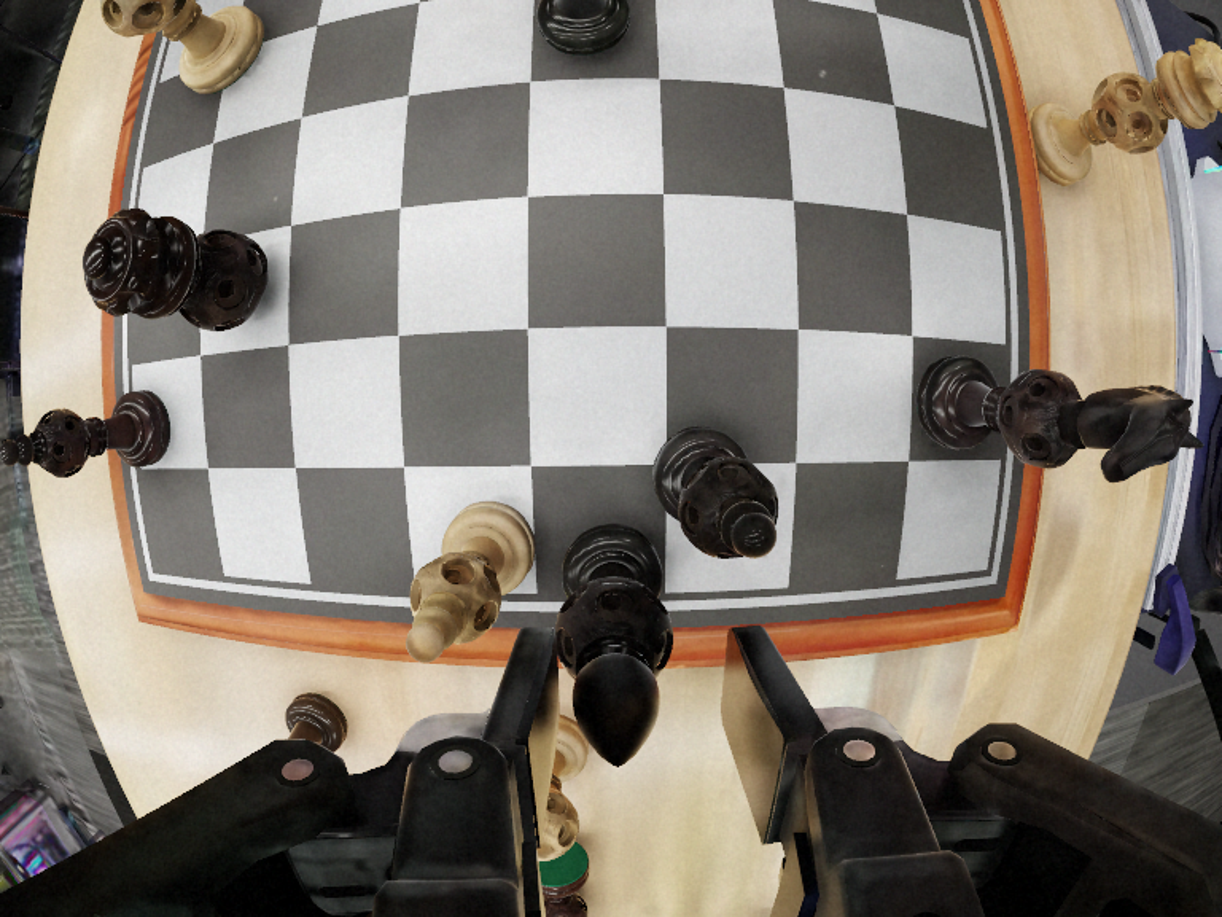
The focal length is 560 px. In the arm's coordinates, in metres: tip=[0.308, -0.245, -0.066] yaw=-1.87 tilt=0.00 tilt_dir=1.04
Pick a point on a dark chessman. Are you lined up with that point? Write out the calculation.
Dark chessman: at (51, 438)
Where the gripper would land: (641, 657)
Offset right in the picture: about -0.174 m
Offset up in the picture: about 0.045 m
Picture right, in the arm's axes = (cos(yaw), sin(yaw)) = (cos(-1.87), sin(-1.87)) = (-0.295, -0.956)
Picture up, in the arm's axes = (-sin(yaw), cos(yaw)) = (0.956, -0.295)
Move = offset right * picture right + offset up * picture up = -0.174 * (-0.295, -0.956) + 0.045 * (0.956, -0.295) = (0.094, 0.153) m
New position = tip + move = (0.308, -0.245) + (0.094, 0.153) = (0.402, -0.092) m
Length of the move = sqrt(0.094^2 + 0.153^2) = 0.180 m
Lined up (within 0.02 m)? 0.180 >= 0.02, so no
